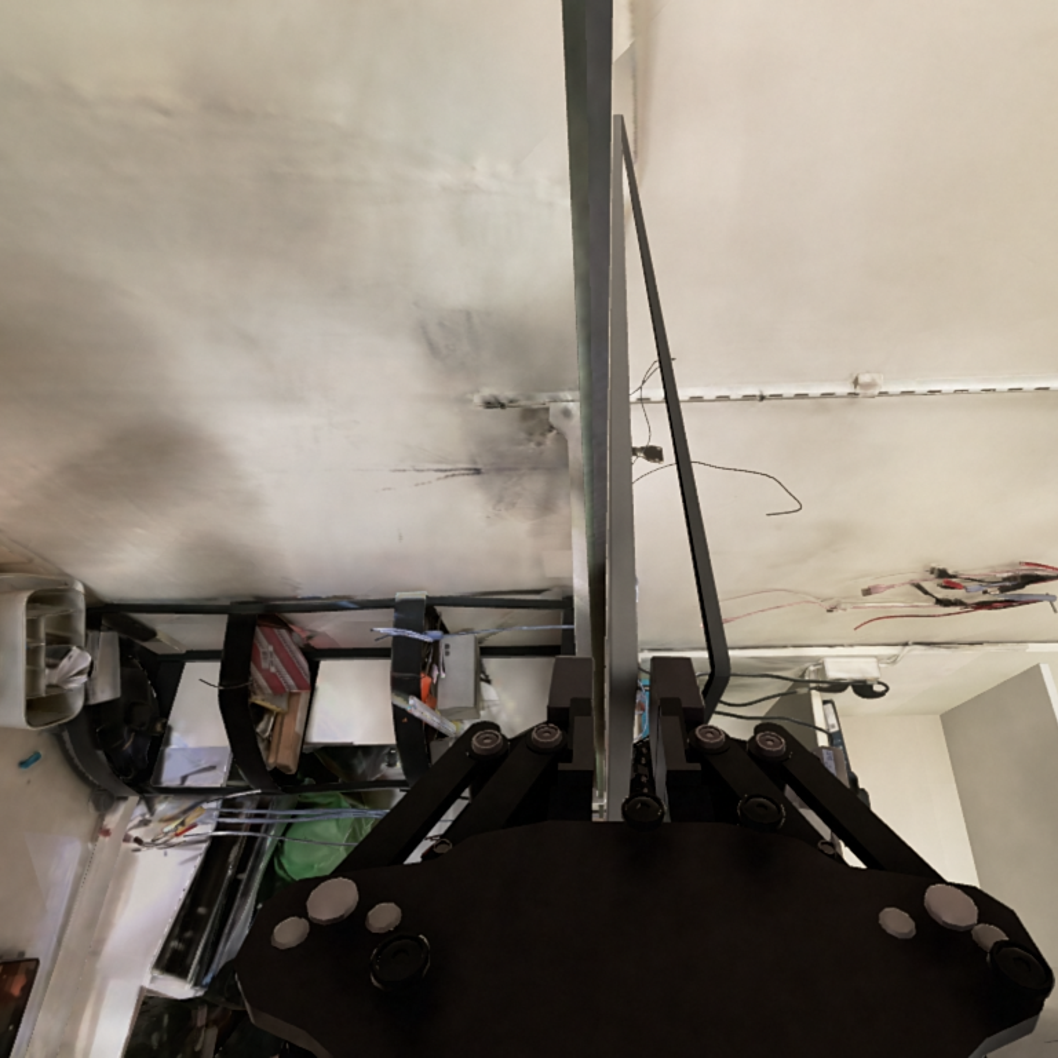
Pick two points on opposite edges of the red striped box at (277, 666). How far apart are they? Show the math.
Real size ≈ 11.0 cm
Edges: (272, 628), (281, 694)
Size in pixels = √((281 − 272)² + (694 − 628)²) = 67 px
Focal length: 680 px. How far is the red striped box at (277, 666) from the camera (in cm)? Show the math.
Distance = focal length × real size ÷ size in pixels = 680 × 11.0 ÷ 67 = 111.6 cm
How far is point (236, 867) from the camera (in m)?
1.207
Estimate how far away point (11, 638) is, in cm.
92.8
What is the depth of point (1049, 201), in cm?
49.0
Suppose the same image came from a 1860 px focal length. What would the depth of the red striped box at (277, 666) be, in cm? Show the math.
Distance = focal length × real size ÷ size in pixels = 1860 × 11.0 ÷ 67 = 305.4 cm
